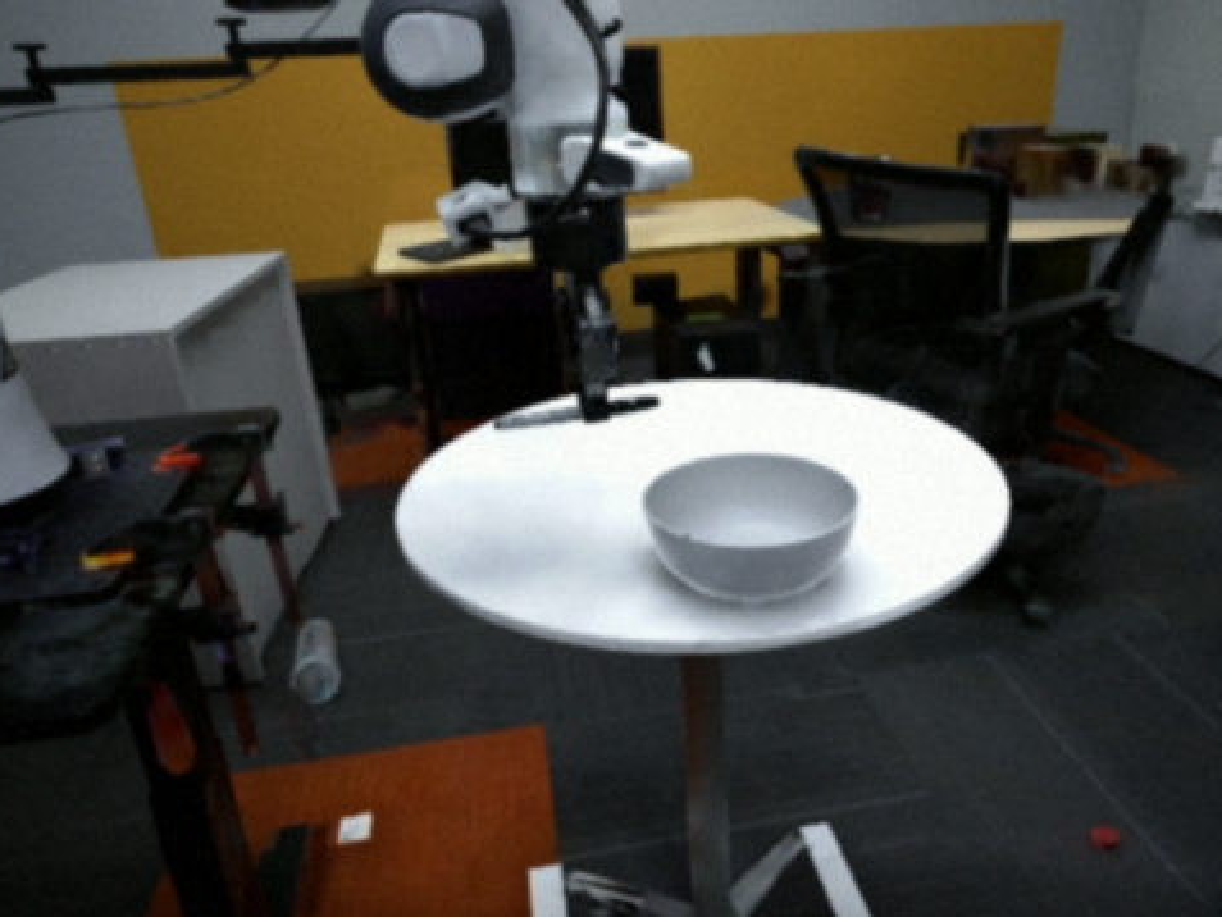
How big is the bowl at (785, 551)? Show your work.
Real span ~ 15.2 cm
Opposite edges: (648, 527), (852, 527)
Span in pixels = 852 - 648 = 204 px
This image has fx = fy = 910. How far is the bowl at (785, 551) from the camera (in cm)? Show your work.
Depth = focal length * real span / span in pixels = 910 * 15.2 / 204 = 67.8 cm
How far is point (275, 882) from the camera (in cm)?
131.1
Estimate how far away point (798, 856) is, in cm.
138.5
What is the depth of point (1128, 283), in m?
2.134
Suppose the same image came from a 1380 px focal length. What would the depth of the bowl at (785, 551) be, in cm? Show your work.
Depth = focal length * real span / span in pixels = 1380 * 15.2 / 204 = 102.8 cm
